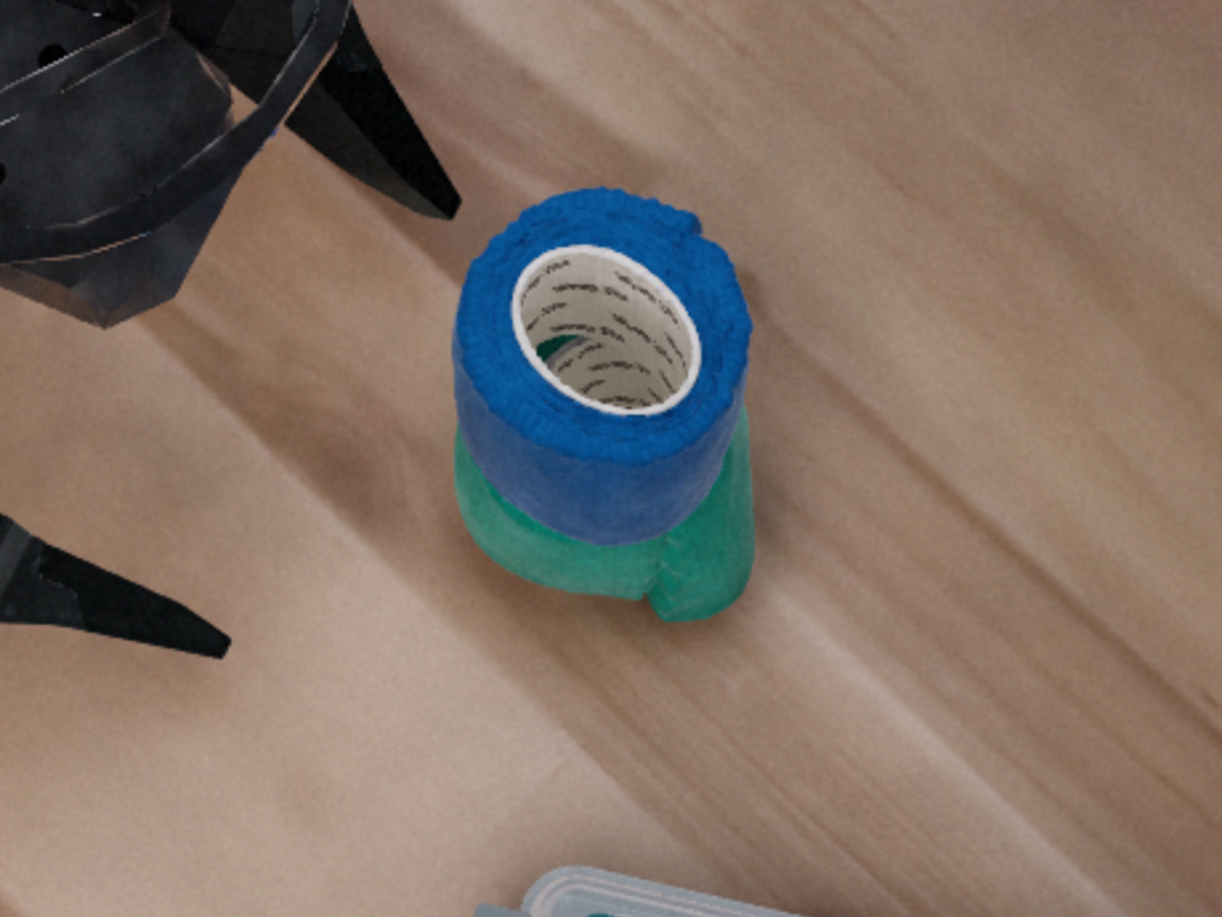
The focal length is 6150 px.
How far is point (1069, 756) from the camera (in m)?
1.048
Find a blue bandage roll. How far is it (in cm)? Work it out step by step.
Location: (630, 493)
Edges: (451, 327), (743, 400)
Apparent size = sqrt((743 - 451)^2 + (400 - 327)^2) = 301 px
Physical size: about 4.7 cm
Depth = focal length * physical size / apparent size = 6150 * 4.7 / 301 = 96.0 cm
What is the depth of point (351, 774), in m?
1.055
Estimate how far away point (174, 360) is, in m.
1.074
